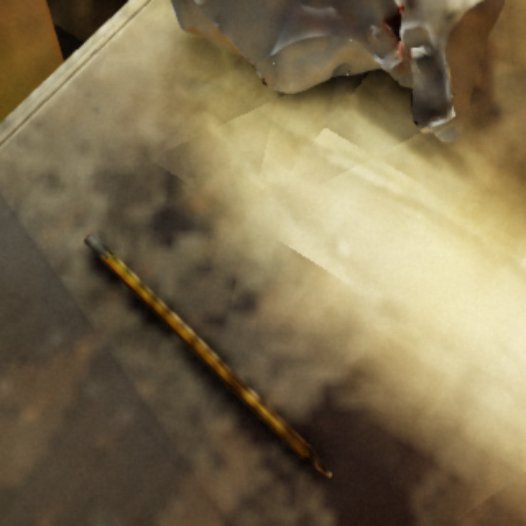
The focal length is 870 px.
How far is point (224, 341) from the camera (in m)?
0.439
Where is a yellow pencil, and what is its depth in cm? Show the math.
Position in the image: (286, 431)
Opposite edges: (85, 236), (331, 478)
Size in pixels = sqrt((331 - 85)**2 + (478 - 236)**2) = 345 px
True size ~ 17.5 cm
Distance = focal length * true size / size in pixels = 870 * 17.5 / 345 = 44.1 cm
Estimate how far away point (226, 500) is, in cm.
40.3
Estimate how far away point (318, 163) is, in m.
0.494
